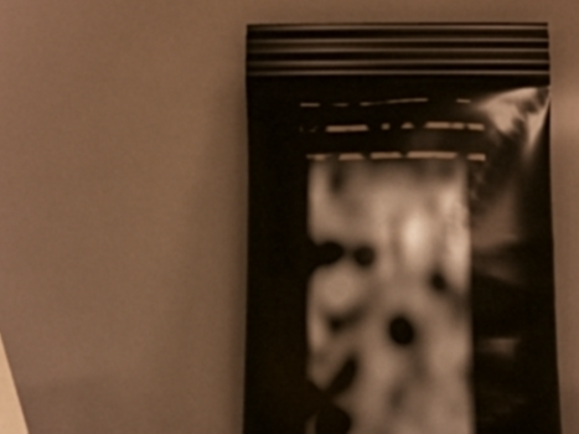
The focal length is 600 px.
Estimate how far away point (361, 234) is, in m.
0.117
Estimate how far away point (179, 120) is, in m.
0.139
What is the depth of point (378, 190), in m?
0.119
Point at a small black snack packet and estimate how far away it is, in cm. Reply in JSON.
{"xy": [437, 135], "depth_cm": 12.3}
